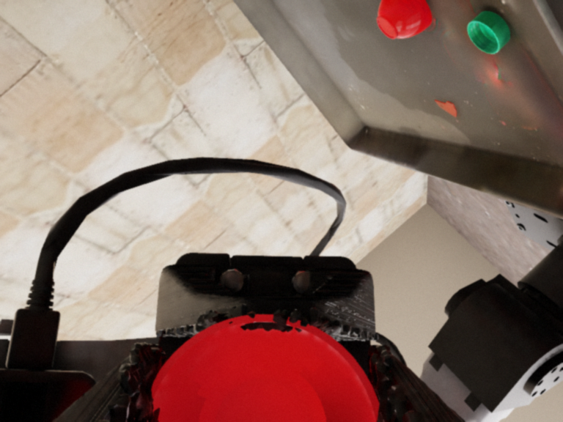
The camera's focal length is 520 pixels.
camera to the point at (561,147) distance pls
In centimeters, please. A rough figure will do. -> That's 37cm.
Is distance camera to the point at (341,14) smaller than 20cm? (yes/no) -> No.
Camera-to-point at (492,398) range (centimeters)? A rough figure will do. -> Somewhere near 37cm.
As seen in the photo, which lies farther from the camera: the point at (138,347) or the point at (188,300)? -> The farther one is the point at (188,300).
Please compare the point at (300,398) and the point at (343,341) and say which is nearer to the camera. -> The point at (300,398) is nearer.
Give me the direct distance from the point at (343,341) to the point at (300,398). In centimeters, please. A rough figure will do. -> Just about 6cm.
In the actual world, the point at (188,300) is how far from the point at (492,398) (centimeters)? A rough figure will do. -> Best guess: 32cm.
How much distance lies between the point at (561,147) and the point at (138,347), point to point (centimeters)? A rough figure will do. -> 37cm or so.
